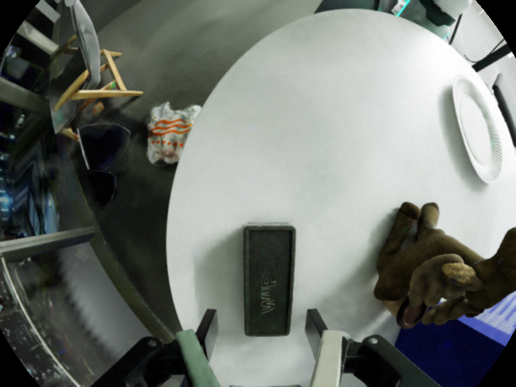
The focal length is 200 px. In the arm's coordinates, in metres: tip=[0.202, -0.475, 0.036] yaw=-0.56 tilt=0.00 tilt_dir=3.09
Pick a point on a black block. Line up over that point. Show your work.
Black block: pixel (264, 318)
Spot straight below the gripper: (261, 288)
Error right in the image ≈ 0.004 m
Error up in the image ≈ -0.036 m
Image right, in the arm's axes = (cos(yaw), sin(yaw)) = (cos(-0.56), sin(-0.56)) = (0.847, -0.531)
Image up, in the arm's axes = (-sin(yaw), cos(yaw)) = (0.531, 0.847)
Move = error right × image right + error up × image up = 0.004 × (0.847, -0.531) + (-0.036) × (0.531, 0.847) = (-0.016, -0.033) m
Goal = tip + move = (0.202, -0.475) + (-0.016, -0.033) = (0.186, -0.508) m
Length of the move = √((-0.016)² + (-0.033)²) = 0.037 m
Lined up to begin with (within 0.02 m)? 0.037 ≥ 0.02, so no
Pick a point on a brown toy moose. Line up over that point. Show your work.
Brown toy moose: pixel (413, 267)
Spot straight below the gripper: (261, 288)
Error right in the image ≈ 0.147 m
Error up in the image ≈ 0.021 m
Image right, in the arm's axes = (cos(yaw), sin(yaw)) = (cos(-0.56), sin(-0.56)) = (0.847, -0.531)
Image up, in the arm's axes = (-sin(yaw), cos(yaw)) = (0.531, 0.847)
Move = error right × image right + error up × image up = 0.147 × (0.847, -0.531) + 0.021 × (0.531, 0.847) = (0.136, -0.060) m
Goal = tip + move = (0.202, -0.475) + (0.136, -0.060) = (0.338, -0.535) m
Length of the move = √(0.136² + (-0.060)²) = 0.149 m
Lined up to begin with (within 0.02 m)? 0.149 ≥ 0.02, so no
